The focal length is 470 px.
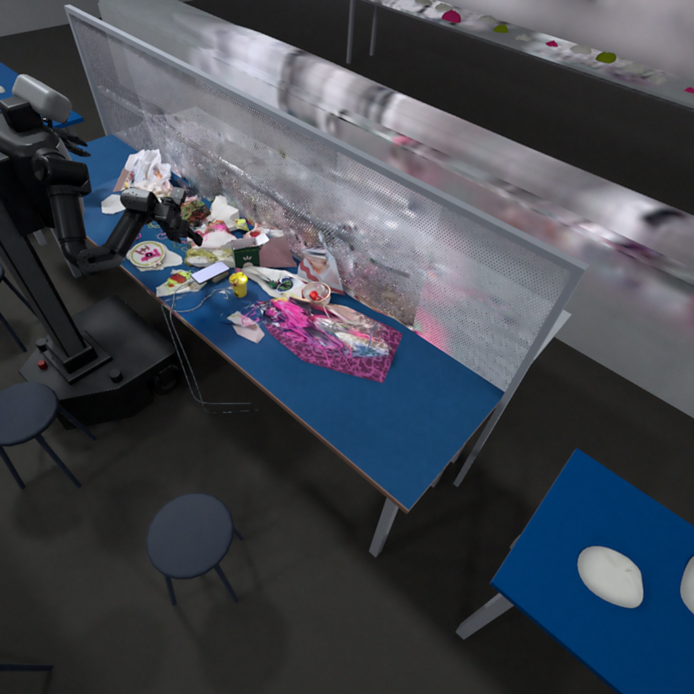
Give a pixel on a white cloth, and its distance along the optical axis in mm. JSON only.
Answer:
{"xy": [215, 243], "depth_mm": 2109}

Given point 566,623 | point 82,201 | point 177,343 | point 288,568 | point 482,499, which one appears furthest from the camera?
point 177,343

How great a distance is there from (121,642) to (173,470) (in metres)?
0.708

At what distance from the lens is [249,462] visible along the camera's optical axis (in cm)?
232.8

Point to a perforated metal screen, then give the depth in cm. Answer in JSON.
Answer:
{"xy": [447, 200], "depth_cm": 144.4}

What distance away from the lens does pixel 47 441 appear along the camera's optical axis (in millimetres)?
2325

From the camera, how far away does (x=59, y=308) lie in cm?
198.7

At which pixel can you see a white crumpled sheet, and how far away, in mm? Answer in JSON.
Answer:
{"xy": [146, 161], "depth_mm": 2468}

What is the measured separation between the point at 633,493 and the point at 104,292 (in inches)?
118.16

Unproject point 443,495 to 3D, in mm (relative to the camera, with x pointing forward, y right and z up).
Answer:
(2290, 468, -718)

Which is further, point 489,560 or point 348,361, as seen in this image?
point 489,560

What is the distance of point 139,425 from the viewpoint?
2.416 meters

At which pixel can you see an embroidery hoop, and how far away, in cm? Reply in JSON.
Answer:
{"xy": [147, 254], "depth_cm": 212.1}

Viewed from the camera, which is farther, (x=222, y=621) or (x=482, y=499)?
(x=482, y=499)

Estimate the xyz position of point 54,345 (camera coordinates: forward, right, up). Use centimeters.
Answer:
(220.5, -136.5, 0.8)

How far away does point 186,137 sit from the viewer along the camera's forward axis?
230.8cm

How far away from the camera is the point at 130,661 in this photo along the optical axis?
1.777 m

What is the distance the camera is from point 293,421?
2497 mm

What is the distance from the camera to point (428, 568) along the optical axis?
2067 millimetres

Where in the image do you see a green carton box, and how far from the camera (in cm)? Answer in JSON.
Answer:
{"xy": [245, 250], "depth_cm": 202.4}

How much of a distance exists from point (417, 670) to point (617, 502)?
1001mm

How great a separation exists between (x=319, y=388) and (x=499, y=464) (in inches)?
47.05
